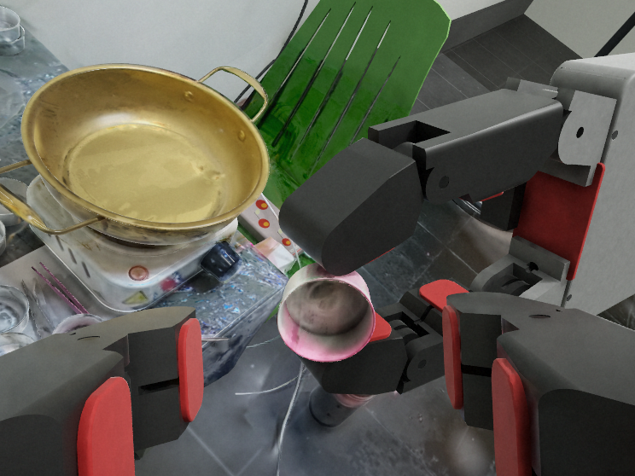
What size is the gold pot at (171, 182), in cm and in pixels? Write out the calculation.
Physical span ≈ 18.9 cm
Opposite edges: (25, 151), (268, 157)
Apparent span = √((268 - 25)² + (157 - 151)²) = 243 px
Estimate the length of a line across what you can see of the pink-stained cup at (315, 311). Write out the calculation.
Physical span ≈ 4.4 cm
Opposite edges: (280, 304), (375, 324)
Apparent span = √((375 - 280)² + (324 - 304)²) = 97 px
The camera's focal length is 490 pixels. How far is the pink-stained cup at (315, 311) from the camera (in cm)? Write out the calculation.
Distance from the camera = focal length × physical span / apparent span = 490 × 4.4 / 97 = 22.2 cm
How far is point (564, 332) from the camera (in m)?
0.121
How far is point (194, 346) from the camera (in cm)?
17.9
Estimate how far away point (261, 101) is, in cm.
87.0
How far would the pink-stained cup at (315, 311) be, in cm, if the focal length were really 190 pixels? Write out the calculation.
Distance from the camera = focal length × physical span / apparent span = 190 × 4.4 / 97 = 8.6 cm
